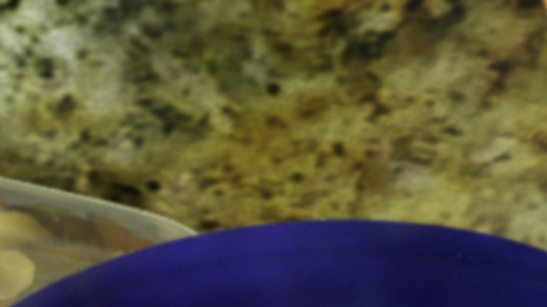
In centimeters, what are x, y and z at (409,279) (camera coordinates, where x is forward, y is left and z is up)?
(15.3, -1.5, -1.4)

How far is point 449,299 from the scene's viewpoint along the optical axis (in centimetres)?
15.2

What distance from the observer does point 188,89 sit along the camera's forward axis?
0.358 metres

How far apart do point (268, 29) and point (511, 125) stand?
0.077m

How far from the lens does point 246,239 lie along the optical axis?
0.155 meters

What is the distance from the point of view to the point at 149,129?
0.366 meters

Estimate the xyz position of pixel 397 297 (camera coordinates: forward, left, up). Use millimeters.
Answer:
(150, -13, -16)

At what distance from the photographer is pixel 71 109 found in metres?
0.358

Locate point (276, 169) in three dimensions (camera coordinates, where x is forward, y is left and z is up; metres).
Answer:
(0.382, -0.001, -0.004)

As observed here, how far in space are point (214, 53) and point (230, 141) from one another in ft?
0.103

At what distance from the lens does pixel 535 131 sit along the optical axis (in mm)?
382

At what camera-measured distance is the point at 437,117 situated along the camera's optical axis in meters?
0.375

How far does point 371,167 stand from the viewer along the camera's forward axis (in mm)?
385

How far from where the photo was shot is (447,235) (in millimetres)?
158

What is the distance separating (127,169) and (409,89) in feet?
0.260
